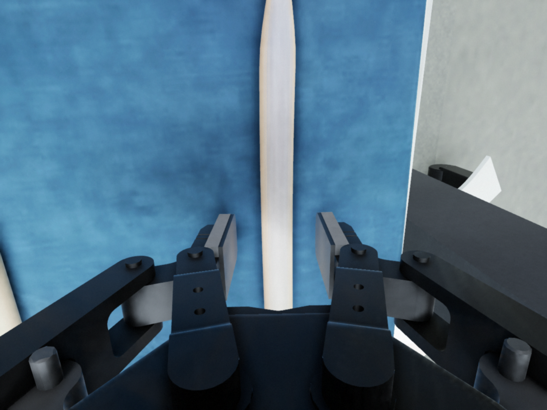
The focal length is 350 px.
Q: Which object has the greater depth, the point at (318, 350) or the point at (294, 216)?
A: point at (294, 216)
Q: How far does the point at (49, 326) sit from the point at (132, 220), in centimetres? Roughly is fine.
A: 8
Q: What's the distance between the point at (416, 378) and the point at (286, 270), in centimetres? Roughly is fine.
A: 10
